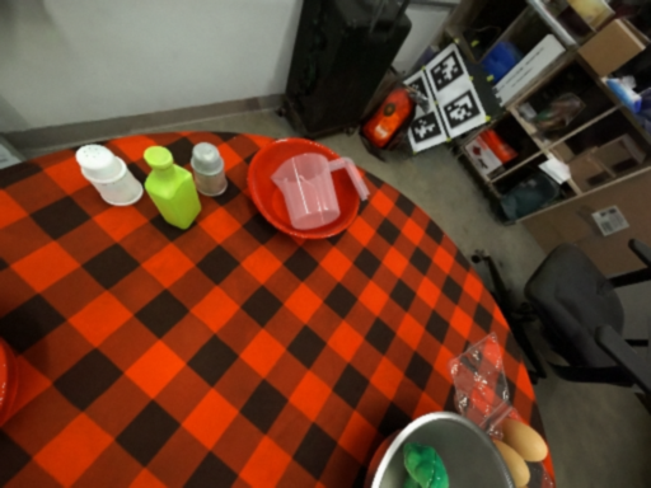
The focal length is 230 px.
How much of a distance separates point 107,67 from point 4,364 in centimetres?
109.9

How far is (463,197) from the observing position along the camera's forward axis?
1.756 meters

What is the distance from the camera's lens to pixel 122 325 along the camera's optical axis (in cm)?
25.2

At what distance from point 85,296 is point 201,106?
120.5cm

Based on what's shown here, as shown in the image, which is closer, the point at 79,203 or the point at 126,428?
the point at 126,428

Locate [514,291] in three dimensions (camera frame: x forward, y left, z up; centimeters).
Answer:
(159.6, -130.0, -32.8)

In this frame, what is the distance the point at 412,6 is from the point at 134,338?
1930mm

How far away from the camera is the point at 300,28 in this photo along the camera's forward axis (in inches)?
40.55

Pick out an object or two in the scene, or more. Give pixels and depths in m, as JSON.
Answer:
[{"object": "green bottle", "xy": [171, 184], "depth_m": 0.232}, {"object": "clear plastic measuring cup", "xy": [312, 197], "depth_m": 0.301}, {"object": "clear plastic egg carton", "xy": [479, 370], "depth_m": 0.337}, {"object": "white shaker", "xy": [94, 164], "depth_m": 0.233}, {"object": "grey shaker", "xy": [211, 179], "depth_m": 0.303}]

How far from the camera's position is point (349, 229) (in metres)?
0.395

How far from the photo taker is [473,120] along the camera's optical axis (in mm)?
1476

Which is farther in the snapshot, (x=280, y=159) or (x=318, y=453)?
(x=280, y=159)

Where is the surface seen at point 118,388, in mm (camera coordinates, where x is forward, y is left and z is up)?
(235, 209, -146)

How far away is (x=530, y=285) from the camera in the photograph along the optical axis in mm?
949

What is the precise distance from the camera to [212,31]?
897mm

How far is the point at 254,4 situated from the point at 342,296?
3.879ft

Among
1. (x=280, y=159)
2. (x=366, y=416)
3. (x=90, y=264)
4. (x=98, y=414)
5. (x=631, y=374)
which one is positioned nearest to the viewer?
(x=98, y=414)

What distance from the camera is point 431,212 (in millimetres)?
1579
